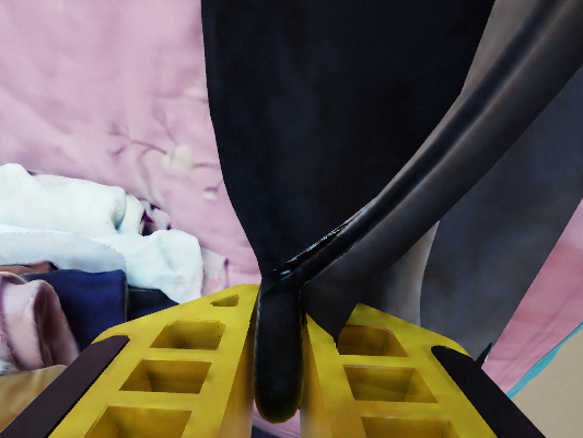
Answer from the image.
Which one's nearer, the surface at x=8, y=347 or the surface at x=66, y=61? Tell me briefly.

It looks like the surface at x=8, y=347 is nearer.

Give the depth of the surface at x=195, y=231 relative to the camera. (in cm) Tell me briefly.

Roughly 30.7 cm.

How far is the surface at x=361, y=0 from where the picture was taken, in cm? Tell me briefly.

18.0 cm from the camera.

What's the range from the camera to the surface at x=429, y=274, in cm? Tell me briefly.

I'd estimate 15.1 cm.

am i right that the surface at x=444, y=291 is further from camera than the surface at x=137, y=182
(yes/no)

No

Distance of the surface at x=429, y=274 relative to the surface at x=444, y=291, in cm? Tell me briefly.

Somewhere around 2.4 cm.

